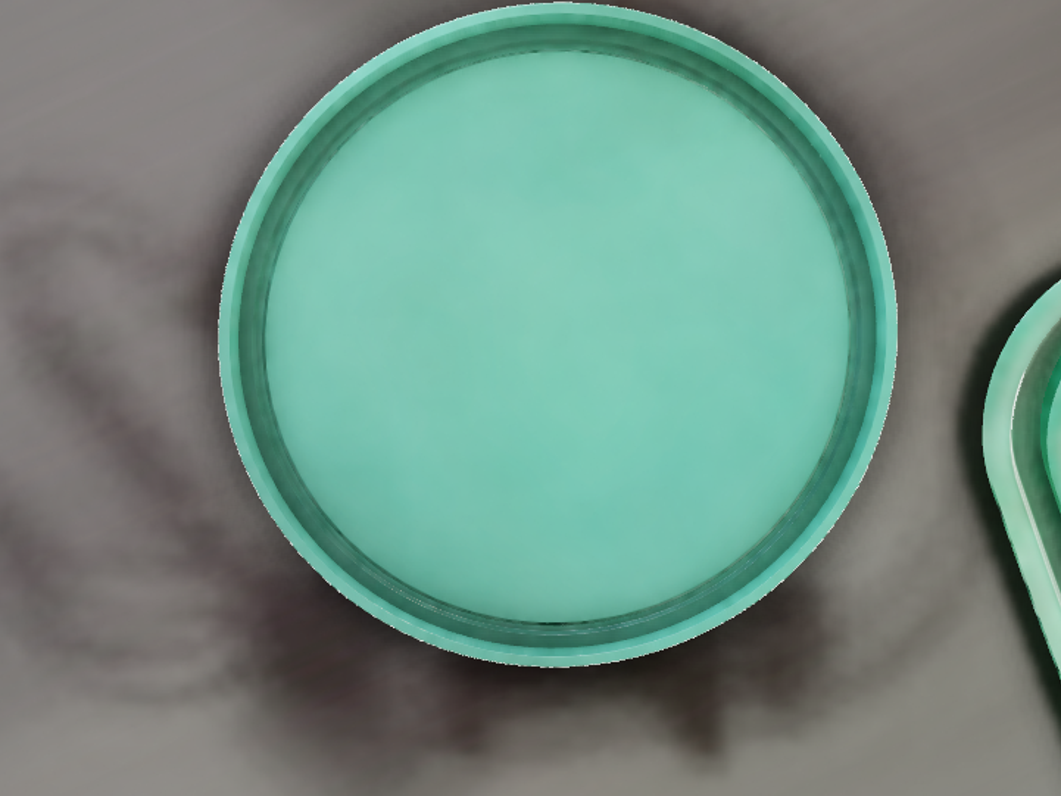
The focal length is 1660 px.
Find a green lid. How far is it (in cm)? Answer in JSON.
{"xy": [608, 371], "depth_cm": 21.9}
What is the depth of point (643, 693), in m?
0.225
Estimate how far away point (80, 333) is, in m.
0.220
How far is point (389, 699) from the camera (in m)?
0.224
